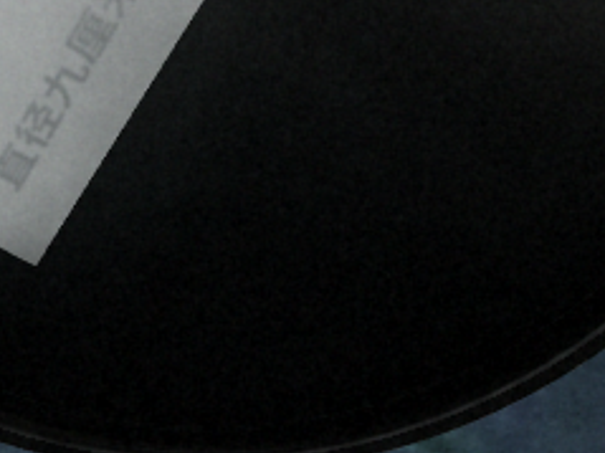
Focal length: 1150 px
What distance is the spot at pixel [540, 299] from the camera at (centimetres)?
8.6 centimetres from the camera.

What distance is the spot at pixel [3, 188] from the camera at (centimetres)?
7.9 centimetres from the camera.

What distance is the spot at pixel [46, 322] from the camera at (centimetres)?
8.4 centimetres from the camera.

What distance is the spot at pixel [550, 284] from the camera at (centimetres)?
8.5 centimetres from the camera.

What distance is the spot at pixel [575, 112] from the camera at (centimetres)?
7.9 centimetres from the camera.

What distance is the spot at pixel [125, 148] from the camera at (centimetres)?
7.8 centimetres from the camera.

